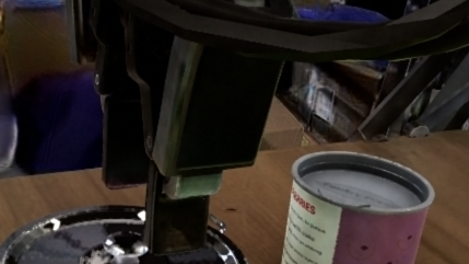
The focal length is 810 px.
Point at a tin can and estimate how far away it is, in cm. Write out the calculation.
Location: (336, 230)
Opposite edges: (288, 216), (417, 248)
Span in pixels = sqrt((417 - 288)^2 + (248 - 216)^2) = 133 px
Real span ≈ 6.0 cm
Depth = focal length * real span / span in pixels = 810 * 6.0 / 133 = 36.5 cm
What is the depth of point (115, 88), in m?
0.311
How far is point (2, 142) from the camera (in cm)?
194.0
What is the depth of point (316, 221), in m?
0.355
